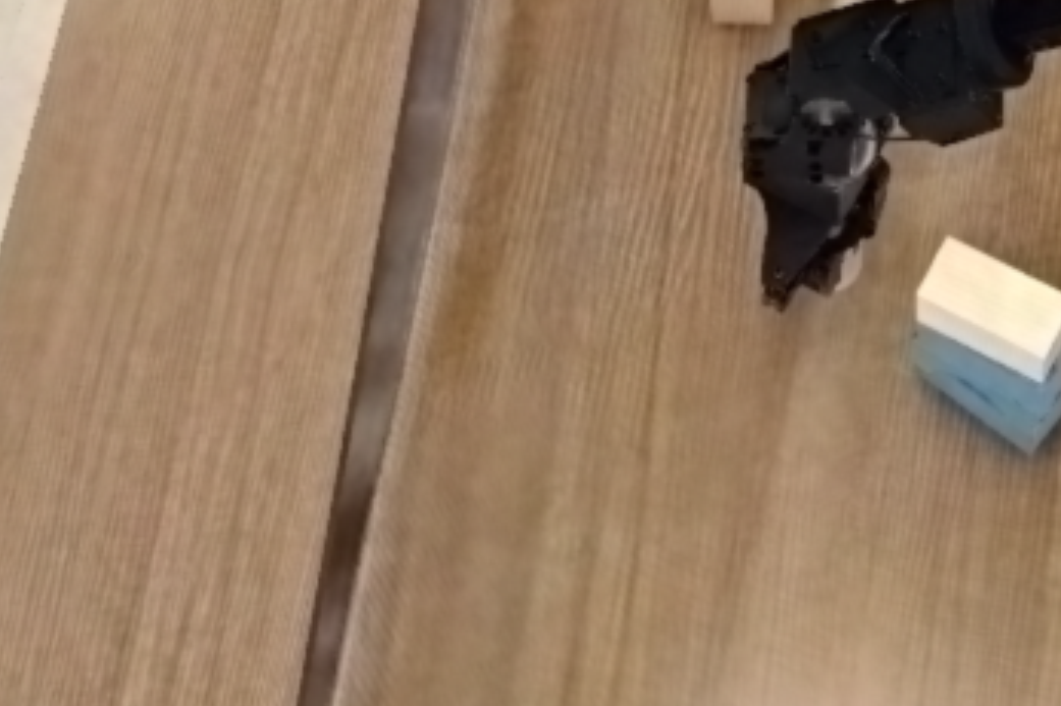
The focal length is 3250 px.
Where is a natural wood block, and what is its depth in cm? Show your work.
Pixel: (1041, 325)
Endpoints: (974, 348), (1014, 269)
Span in the image = sqrt((1014 - 974)^2 + (348 - 269)^2) = 89 px
Physical span: about 3.8 cm
Depth = focal length * physical span / span in the image = 3250 * 3.8 / 89 = 138.8 cm
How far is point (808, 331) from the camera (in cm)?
145.9
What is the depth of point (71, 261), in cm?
133.6
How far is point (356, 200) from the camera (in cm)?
134.8
